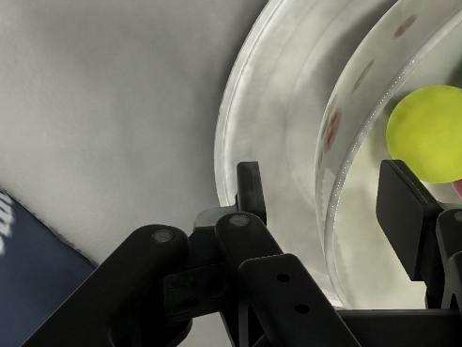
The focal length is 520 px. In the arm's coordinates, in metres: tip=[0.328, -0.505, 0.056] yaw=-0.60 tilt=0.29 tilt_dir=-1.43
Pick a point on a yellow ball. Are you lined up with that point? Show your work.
Yellow ball: pixel (445, 117)
Where the gripper would land: (271, 109)
Offset right in the image: about 0.057 m
Offset up in the image: about 0.007 m
Image right, in the arm's axes = (cos(yaw), sin(yaw)) = (cos(-0.60), sin(-0.60)) = (0.825, -0.565)
Image up, in the arm's axes = (-sin(yaw), cos(yaw)) = (0.565, 0.825)
Move = offset right * image right + offset up * image up = 0.057 * (0.825, -0.565) + 0.007 * (0.565, 0.825) = (0.051, -0.026) m
Goal = tip + move = (0.328, -0.505) + (0.051, -0.026) = (0.379, -0.531) m
Length of the move = sqrt(0.051^2 + (-0.026)^2) = 0.057 m
Lined up (within 0.02 m)? 0.057 >= 0.02, so no
